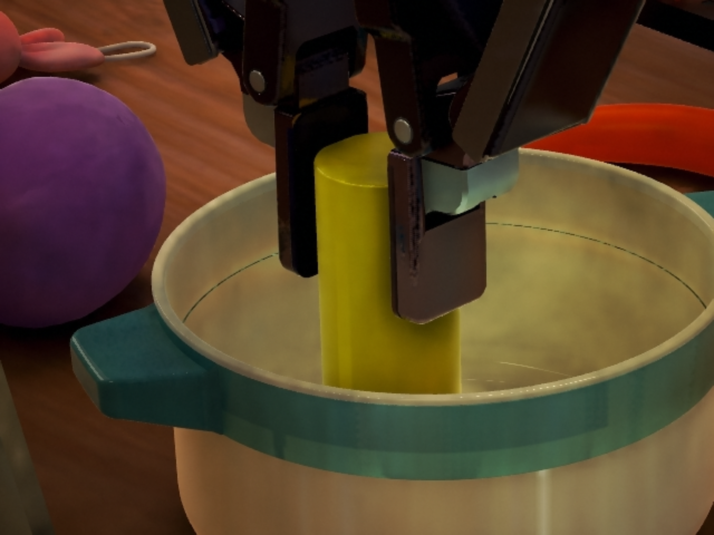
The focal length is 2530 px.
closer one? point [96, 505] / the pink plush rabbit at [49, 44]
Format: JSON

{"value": "point [96, 505]"}

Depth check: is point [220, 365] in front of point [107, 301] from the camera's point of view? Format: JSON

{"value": true}

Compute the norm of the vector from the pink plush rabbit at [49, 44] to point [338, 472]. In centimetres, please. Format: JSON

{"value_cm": 34.3}

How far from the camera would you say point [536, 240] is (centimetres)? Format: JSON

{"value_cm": 60.1}

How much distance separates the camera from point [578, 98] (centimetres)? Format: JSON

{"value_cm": 48.2}

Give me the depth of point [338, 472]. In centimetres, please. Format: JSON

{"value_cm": 50.0}

